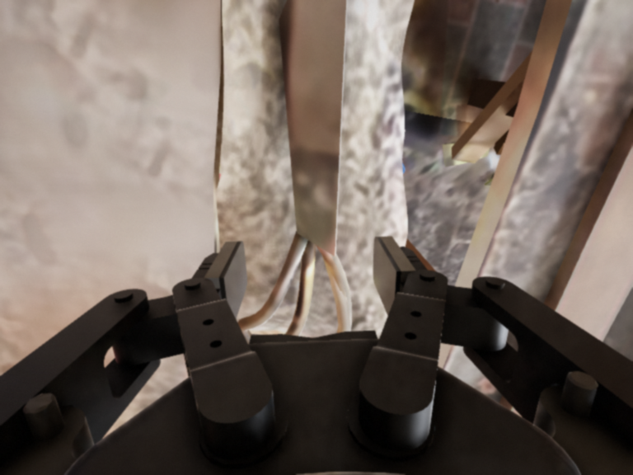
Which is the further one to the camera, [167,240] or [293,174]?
[167,240]

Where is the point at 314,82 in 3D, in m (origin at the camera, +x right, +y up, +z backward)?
(-0.001, 0.076, -0.177)

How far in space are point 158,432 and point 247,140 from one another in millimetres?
160

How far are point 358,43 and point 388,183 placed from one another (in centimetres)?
7.9

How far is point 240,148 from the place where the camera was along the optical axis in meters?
0.20

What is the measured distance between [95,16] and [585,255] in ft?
0.99

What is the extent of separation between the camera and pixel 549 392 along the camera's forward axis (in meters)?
0.08

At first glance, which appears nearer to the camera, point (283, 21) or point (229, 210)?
point (283, 21)

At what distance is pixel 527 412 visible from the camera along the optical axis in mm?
90

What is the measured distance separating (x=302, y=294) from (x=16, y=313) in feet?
0.60

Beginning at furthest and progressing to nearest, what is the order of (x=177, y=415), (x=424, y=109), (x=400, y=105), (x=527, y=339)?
(x=424, y=109), (x=400, y=105), (x=527, y=339), (x=177, y=415)

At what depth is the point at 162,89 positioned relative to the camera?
185mm

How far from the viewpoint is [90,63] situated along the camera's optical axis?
18.0 centimetres

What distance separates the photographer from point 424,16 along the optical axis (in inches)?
32.16

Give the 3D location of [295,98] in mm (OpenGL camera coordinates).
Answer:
(-11, 69, -181)

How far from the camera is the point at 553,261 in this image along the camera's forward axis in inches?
9.42

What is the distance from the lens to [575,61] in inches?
7.32
